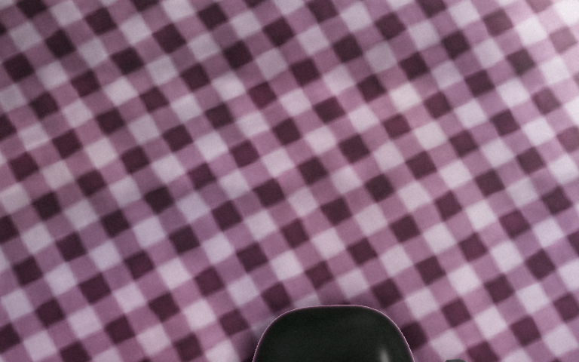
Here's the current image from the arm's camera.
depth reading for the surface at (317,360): 4.2 inches
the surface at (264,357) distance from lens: 4.3 inches
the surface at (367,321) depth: 4.3 inches
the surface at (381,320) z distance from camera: 4.3 inches
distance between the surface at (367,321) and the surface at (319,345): 0.3 inches
